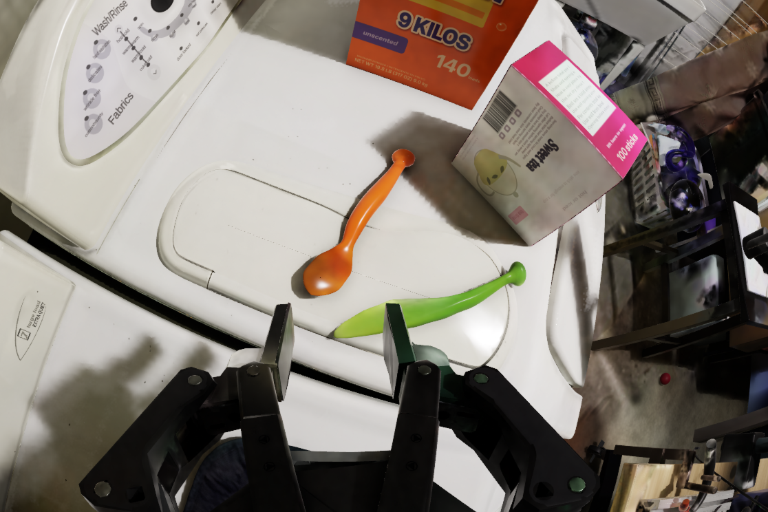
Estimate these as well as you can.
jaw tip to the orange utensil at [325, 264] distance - 5.7in
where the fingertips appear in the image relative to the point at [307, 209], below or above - Below
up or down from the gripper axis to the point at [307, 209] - Down
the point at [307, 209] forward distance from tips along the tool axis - 7.1in
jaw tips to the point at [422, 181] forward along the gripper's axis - 8.7in
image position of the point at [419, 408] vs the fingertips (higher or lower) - Lower
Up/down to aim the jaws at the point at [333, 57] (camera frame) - Up
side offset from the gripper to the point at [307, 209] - Left 1.0in
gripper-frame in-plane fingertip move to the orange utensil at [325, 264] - Left 0.4in, then down 2.0in
